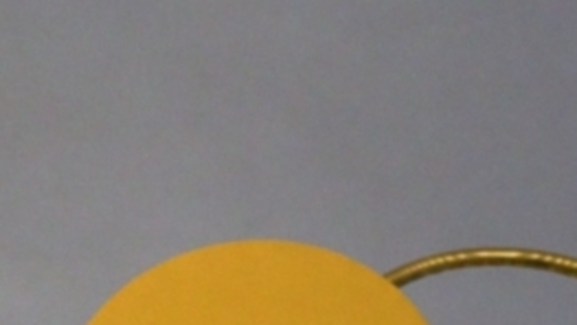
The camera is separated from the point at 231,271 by 16.2 cm.
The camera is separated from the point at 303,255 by 16.3 cm.
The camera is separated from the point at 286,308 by 15.4 cm.
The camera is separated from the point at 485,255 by 16.8 cm.
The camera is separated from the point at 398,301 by 15.1 cm.
